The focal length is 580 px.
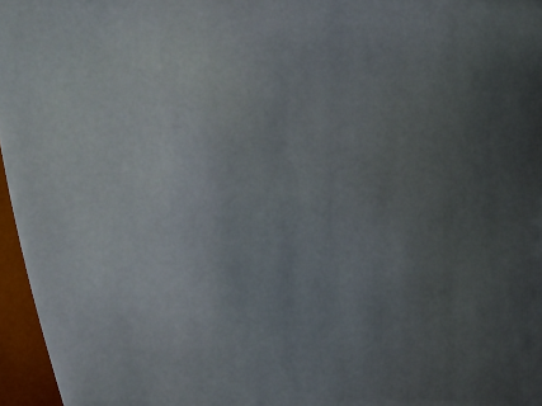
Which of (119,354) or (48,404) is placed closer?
(119,354)

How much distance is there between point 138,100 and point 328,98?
0.048ft

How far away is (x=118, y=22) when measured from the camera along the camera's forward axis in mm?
42

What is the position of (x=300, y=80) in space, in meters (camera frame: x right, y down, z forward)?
(0.002, -0.008, 0.036)

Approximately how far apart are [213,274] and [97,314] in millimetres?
17

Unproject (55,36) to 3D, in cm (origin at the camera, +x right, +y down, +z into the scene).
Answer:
(-1.8, -1.4, 4.8)

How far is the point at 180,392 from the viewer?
4.6cm

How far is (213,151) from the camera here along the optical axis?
0.039 metres

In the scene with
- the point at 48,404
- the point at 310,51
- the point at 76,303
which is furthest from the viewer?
the point at 48,404

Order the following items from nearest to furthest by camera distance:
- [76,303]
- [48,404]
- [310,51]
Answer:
[310,51] → [76,303] → [48,404]

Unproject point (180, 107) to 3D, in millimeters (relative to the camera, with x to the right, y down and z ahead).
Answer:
(-6, -7, 40)

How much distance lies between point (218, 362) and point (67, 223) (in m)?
0.021

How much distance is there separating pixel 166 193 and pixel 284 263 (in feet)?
0.034

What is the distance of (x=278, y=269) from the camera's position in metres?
0.039

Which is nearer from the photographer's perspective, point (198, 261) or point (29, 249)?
point (198, 261)

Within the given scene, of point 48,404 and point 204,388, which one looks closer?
point 204,388

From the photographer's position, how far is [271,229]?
0.039 meters

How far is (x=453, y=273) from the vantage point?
0.038 metres

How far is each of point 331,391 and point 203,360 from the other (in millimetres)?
10

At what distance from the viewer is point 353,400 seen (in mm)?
40

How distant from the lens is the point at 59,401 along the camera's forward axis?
0.259 m

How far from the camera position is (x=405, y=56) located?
0.035 meters
